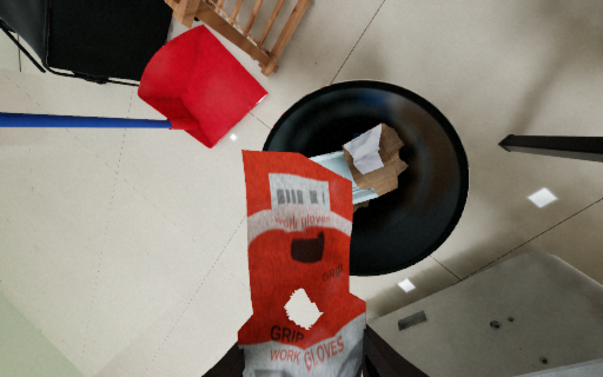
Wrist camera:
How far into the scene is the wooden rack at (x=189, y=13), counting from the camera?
about 0.245 meters
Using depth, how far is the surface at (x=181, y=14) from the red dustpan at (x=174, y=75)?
about 0.399 meters
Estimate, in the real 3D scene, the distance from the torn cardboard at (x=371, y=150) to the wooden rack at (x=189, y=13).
about 0.341 meters
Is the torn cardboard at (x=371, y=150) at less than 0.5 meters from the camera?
yes
